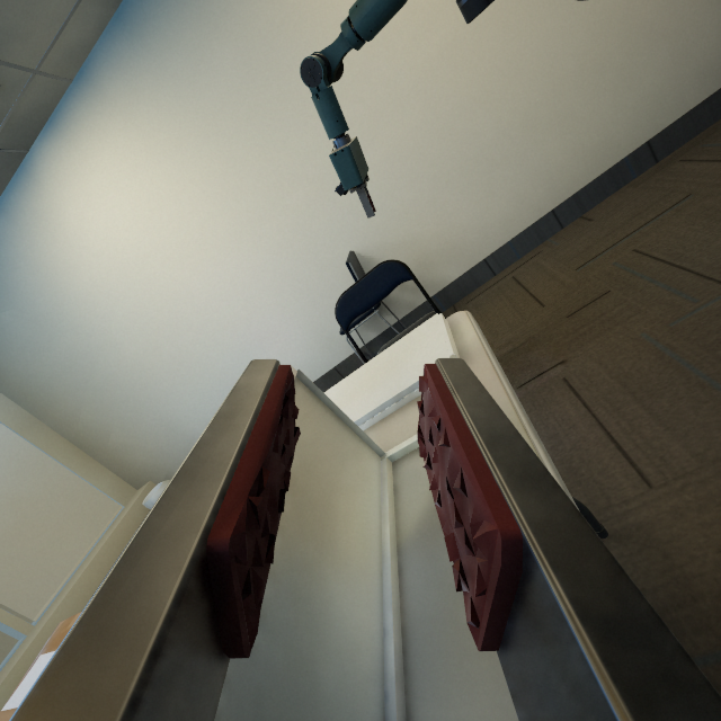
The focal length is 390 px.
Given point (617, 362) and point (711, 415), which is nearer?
point (711, 415)

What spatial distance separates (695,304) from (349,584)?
65.81 inches

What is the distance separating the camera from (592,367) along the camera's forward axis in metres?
1.551

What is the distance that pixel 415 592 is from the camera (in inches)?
17.82

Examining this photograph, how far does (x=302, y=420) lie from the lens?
1.803ft

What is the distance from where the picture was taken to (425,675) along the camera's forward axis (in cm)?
37.7

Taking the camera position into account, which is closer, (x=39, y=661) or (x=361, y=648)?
(x=361, y=648)

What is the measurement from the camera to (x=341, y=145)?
2.640 feet

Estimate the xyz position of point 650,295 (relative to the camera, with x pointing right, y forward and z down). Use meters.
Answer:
(1.218, 1.625, -0.272)

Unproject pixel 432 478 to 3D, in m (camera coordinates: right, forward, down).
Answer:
(0.011, 0.062, 0.019)

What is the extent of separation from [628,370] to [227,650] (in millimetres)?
1708

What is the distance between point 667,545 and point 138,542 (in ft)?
4.217

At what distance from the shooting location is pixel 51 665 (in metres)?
0.025

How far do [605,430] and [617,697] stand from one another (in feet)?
5.021

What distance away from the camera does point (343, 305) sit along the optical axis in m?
1.880

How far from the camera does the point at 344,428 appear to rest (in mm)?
635

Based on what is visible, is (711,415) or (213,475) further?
(711,415)

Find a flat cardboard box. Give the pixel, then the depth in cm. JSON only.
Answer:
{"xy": [67, 624], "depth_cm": 98.3}
